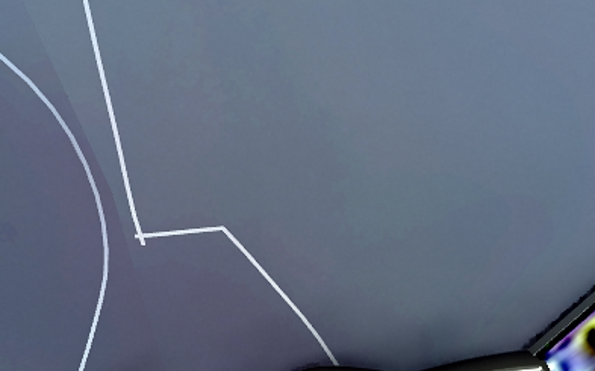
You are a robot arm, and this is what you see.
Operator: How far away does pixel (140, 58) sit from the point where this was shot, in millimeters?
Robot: I'd estimate 110 millimeters.
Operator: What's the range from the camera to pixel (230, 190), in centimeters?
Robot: Around 12.7 centimeters.
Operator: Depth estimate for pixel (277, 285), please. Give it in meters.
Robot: 0.141 meters or so.
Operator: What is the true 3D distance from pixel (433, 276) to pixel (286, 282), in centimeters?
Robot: The distance is about 6.6 centimeters.
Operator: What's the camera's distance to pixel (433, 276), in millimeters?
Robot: Approximately 140 millimeters.
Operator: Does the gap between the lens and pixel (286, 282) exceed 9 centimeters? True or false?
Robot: true
